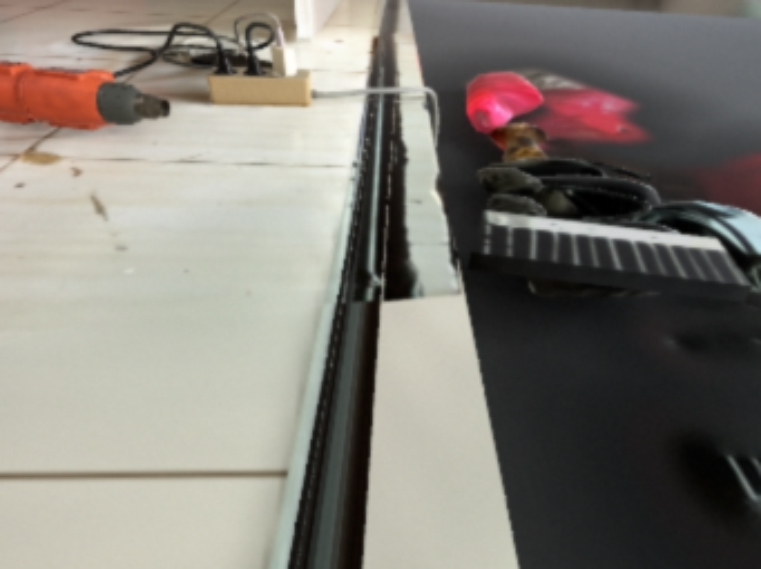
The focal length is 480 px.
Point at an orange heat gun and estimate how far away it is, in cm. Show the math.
Pixel: (63, 92)
Edge pixels: (69, 127), (75, 69)
Size in pixels = √((75 − 69)² + (127 − 69)²) = 58 px
Actual size ≈ 7.5 cm
Depth = focal length × actual size ÷ size in pixels = 480 × 7.5 ÷ 58 = 62.1 cm
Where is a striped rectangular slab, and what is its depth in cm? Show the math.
Pixel: (534, 237)
Edge pixels: (475, 239), (743, 272)
Size in pixels = √((743 − 475)² + (272 − 239)²) = 270 px
Actual size ≈ 29.6 cm
Depth = focal length × actual size ÷ size in pixels = 480 × 29.6 ÷ 270 = 52.6 cm
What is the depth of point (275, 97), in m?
0.762
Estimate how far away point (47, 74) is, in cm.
61.2
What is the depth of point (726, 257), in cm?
55.1
